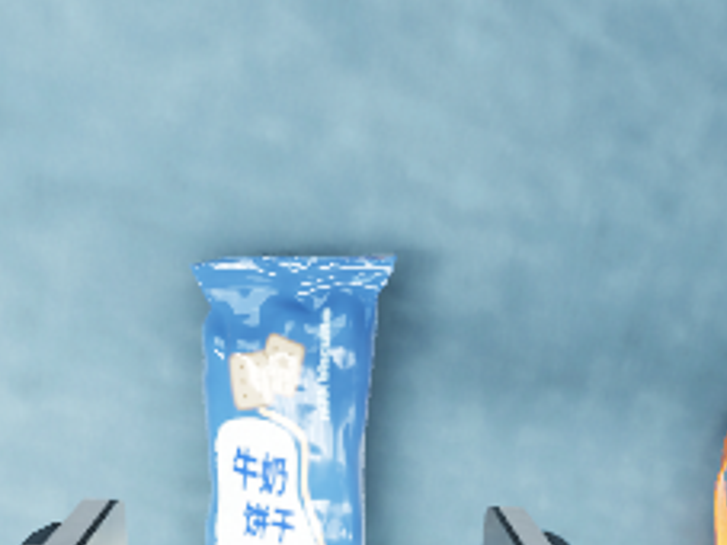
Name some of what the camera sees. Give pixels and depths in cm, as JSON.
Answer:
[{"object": "blue snack packet", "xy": [302, 453], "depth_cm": 20.9}]

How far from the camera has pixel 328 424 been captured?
0.210 meters

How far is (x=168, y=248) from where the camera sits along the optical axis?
0.236 metres

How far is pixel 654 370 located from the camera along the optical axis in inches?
9.82

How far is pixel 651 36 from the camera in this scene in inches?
9.56

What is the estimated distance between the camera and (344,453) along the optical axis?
0.212m

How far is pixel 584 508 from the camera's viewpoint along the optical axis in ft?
0.823

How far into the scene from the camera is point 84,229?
0.769 ft

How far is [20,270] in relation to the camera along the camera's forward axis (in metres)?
0.234

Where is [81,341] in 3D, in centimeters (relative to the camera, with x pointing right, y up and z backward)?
(-9.0, -2.5, -23.6)
